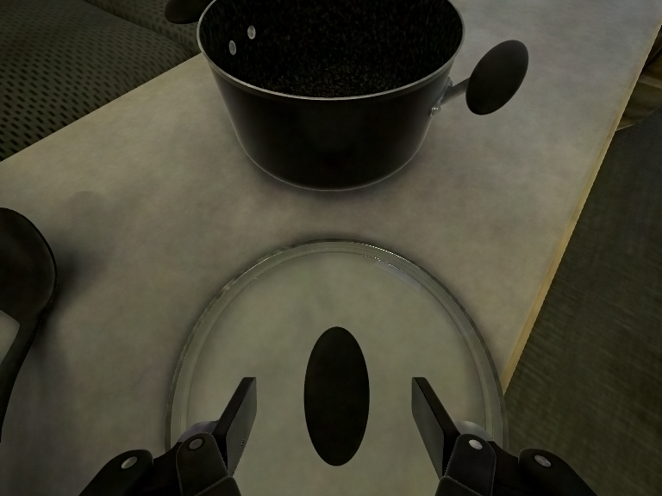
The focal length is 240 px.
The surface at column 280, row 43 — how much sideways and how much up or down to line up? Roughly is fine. Left by 0.06m and up by 0.32m.
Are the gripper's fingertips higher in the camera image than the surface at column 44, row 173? No.
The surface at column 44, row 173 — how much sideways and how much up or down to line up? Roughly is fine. Left by 0.33m and up by 0.15m.
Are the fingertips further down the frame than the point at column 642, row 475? No.
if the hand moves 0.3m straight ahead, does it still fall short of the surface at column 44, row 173 No.
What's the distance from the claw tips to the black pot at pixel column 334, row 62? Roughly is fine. Roughly 0.39m.
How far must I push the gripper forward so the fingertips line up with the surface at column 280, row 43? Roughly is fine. Roughly 0.19m.
